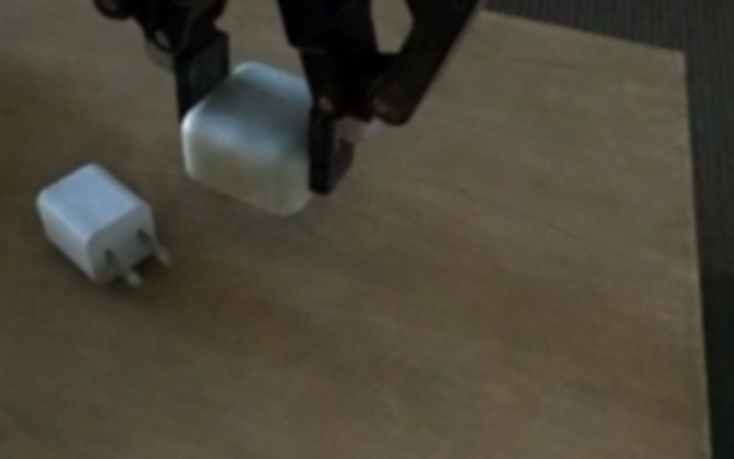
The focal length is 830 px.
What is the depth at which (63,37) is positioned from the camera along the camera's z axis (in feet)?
1.247

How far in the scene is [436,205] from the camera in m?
0.329

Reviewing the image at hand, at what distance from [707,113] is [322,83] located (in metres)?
1.518

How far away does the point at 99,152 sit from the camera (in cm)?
33.4

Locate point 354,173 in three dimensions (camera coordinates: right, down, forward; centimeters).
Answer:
(-0.5, -2.3, 33.8)

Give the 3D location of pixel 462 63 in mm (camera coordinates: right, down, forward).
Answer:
(46, -80, 393)

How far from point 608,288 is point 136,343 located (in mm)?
169

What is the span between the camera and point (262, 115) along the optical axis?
0.278 meters

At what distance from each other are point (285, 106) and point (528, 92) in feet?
0.478

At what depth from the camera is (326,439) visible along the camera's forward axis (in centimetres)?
26.0

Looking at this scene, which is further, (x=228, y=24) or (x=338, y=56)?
(x=228, y=24)

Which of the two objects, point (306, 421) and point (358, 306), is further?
point (358, 306)

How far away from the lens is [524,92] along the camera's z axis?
1.253 ft

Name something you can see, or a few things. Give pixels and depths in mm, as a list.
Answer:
- small white charger (108, 244): 281 mm

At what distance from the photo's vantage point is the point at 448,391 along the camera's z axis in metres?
0.274

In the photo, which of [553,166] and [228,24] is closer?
[553,166]

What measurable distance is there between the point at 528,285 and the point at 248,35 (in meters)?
0.183

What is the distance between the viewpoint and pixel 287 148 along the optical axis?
26.9 centimetres
